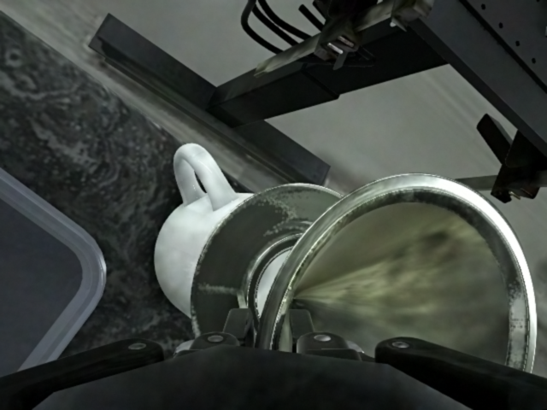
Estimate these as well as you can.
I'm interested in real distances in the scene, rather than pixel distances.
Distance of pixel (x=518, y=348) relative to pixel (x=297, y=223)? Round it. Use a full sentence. Pixel (x=297, y=223) and pixel (x=518, y=348) sit about 0.10 meters from each other.
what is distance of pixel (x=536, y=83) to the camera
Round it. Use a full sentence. The camera sees pixel (x=536, y=83) at a depth of 0.51 meters.
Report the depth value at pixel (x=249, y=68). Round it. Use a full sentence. Looking through the camera, pixel (x=249, y=68) is about 1.29 meters away.
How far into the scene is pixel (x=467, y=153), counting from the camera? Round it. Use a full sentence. The z-distance from the camera to pixel (x=467, y=153) is 1.61 meters.
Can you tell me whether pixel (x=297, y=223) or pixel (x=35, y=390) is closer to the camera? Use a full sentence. Measured from the camera, the closer of pixel (x=297, y=223) and pixel (x=35, y=390) is pixel (x=35, y=390).
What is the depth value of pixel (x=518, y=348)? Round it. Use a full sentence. The camera depth at pixel (x=518, y=348) is 0.19 meters.
